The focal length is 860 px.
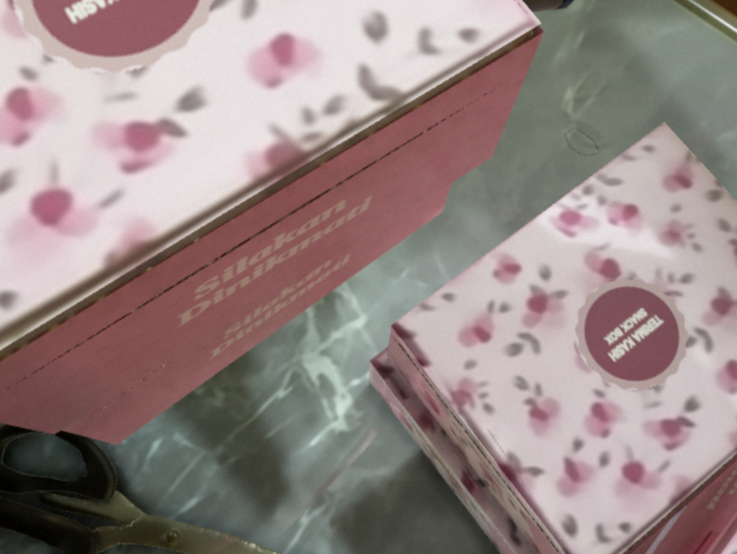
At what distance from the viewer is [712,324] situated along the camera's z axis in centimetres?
33.1

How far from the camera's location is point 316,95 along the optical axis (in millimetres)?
175

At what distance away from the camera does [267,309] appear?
0.893 feet

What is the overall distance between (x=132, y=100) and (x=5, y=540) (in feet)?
1.141

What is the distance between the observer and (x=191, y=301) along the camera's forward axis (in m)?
0.197

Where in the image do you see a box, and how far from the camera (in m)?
[495, 521], 0.380 m

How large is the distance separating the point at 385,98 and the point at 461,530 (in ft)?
1.058

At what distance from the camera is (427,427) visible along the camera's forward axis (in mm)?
391

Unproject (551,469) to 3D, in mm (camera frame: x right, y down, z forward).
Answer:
(67, 70, 316)

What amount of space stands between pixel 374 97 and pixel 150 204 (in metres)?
0.050

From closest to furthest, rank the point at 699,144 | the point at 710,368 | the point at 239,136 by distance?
1. the point at 239,136
2. the point at 710,368
3. the point at 699,144

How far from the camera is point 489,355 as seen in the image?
327mm

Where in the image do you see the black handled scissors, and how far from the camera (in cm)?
[78,536], 43.6 cm

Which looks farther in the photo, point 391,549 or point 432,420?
point 391,549

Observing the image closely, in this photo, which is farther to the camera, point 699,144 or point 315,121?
point 699,144

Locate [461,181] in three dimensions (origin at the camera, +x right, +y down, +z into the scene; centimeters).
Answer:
(5.4, -5.5, 49.9)

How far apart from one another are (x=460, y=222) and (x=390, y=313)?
67 mm

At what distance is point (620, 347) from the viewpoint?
0.328 meters

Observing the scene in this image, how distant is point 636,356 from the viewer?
1.074ft
